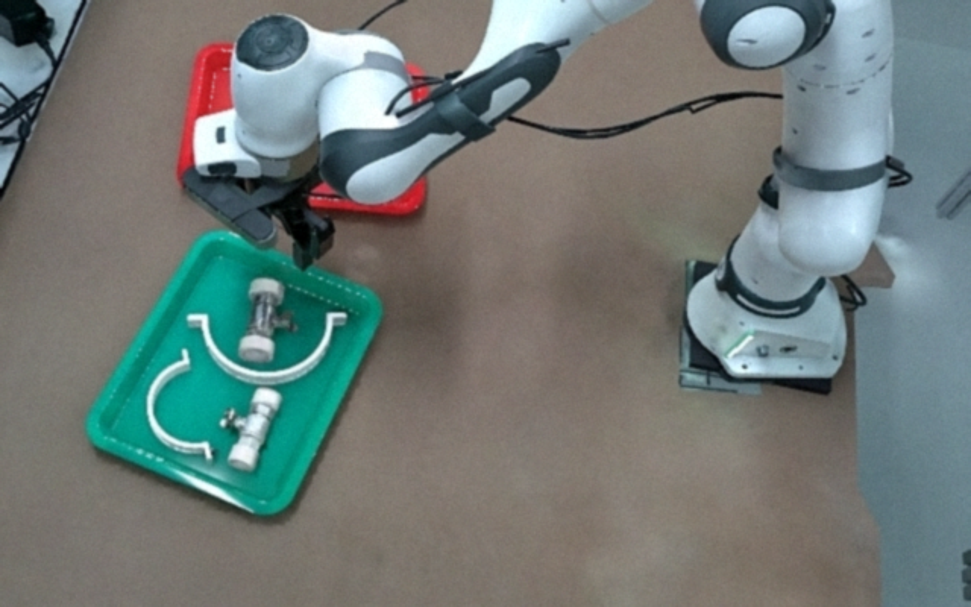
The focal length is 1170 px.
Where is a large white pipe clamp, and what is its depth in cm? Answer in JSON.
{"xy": [261, 378], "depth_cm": 146.2}
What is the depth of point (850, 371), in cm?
163.3
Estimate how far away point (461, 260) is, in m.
1.617
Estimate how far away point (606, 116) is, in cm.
178.2
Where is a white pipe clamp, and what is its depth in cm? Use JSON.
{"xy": [179, 446], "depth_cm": 141.0}
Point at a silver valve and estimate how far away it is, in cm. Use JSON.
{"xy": [252, 343], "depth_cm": 145.4}
